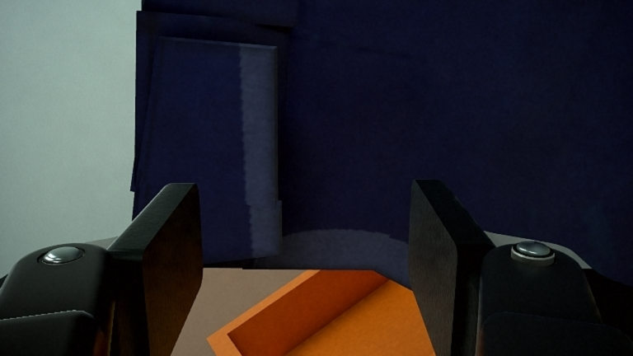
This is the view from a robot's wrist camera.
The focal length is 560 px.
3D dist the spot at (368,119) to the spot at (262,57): 7.6 centimeters
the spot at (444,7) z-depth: 27.4 centimeters
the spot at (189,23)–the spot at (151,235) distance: 18.5 centimeters
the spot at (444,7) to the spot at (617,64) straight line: 9.2 centimeters
